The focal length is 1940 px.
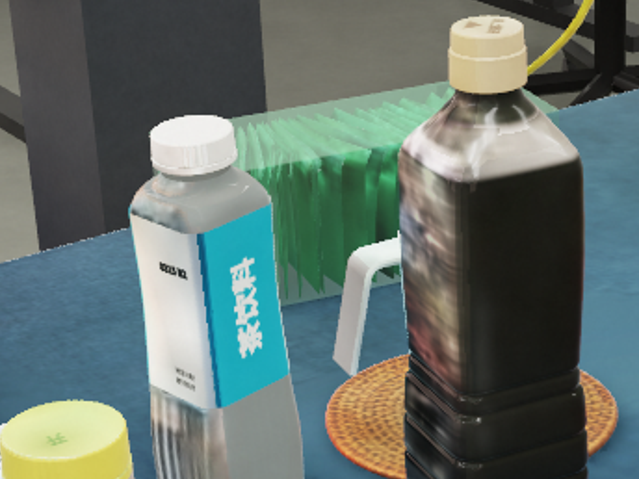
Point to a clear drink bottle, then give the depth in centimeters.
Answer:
(210, 379), 91.2 centimeters

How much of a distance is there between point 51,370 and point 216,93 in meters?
0.368

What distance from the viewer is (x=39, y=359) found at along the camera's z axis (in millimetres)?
1143

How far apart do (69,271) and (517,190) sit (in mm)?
524

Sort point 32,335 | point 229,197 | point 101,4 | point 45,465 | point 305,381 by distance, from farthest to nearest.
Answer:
point 101,4 → point 32,335 → point 305,381 → point 229,197 → point 45,465

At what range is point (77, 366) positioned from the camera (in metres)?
1.131

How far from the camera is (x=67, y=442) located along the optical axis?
587mm

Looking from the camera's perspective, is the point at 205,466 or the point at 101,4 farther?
the point at 101,4

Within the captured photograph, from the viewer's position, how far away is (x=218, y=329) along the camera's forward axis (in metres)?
0.904

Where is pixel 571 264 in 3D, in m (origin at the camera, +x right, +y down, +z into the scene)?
(0.107, 0.011, 0.821)

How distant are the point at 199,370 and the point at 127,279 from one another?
34.1 cm

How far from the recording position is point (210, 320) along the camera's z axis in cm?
90.1

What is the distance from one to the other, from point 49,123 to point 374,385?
1.603 feet

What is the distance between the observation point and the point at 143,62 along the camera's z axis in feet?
4.589

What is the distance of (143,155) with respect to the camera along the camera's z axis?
142.2cm

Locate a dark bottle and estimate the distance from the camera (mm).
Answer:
[483,158], 792 mm

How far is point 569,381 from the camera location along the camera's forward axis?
33.21 inches

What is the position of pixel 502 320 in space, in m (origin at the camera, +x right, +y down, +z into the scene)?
(0.077, 0.034, 0.816)

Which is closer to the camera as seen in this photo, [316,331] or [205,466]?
[205,466]
